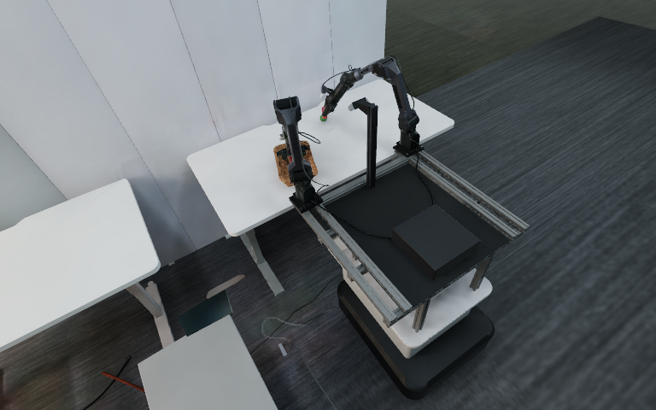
The depth of the surface at (465, 329) is 1.72 meters.
The surface at (51, 339) lies at roughly 2.06 meters from the camera.
The depth of the surface at (532, 179) is 2.67 meters.
In camera coordinates, the surface at (251, 307) has a depth of 2.11 meters.
The camera is separated from the surface at (467, 197) by 1.51 meters.
Seen from the camera, the surface at (122, 306) lies at a depth of 2.18 meters.
The straight-line distance between the surface at (465, 329) and the surface at (122, 306) is 2.03 meters.
